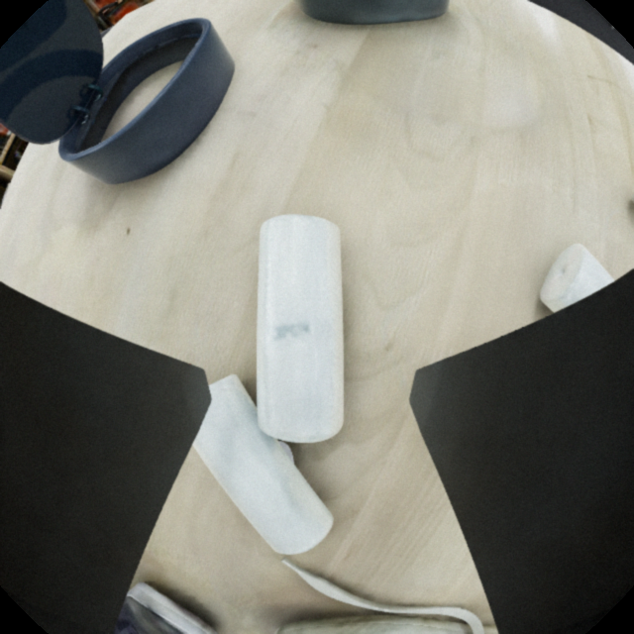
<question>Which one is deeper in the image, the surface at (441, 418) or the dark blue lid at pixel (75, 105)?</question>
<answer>the dark blue lid at pixel (75, 105)</answer>
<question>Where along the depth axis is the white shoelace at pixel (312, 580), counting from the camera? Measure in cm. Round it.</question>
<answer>11 cm</answer>
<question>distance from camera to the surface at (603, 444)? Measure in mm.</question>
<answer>17 mm</answer>
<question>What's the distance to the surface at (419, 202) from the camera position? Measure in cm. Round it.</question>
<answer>12 cm</answer>
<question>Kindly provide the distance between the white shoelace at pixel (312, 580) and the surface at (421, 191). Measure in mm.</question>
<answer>211 mm</answer>
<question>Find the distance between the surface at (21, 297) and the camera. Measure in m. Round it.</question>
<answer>0.02 m</answer>
